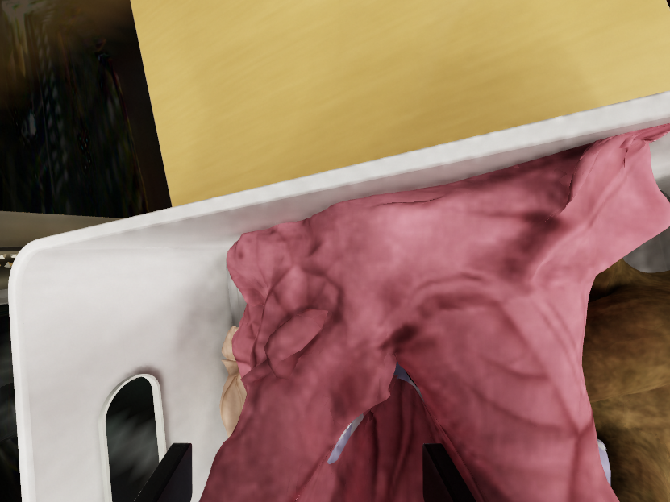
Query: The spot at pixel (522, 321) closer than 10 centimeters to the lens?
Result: yep
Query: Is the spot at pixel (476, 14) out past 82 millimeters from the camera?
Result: yep
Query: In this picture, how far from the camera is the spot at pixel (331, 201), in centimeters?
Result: 9.8 centimeters
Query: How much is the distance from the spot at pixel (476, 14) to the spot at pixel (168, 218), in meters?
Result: 0.285 meters
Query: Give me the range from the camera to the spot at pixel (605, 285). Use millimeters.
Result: 125 millimeters
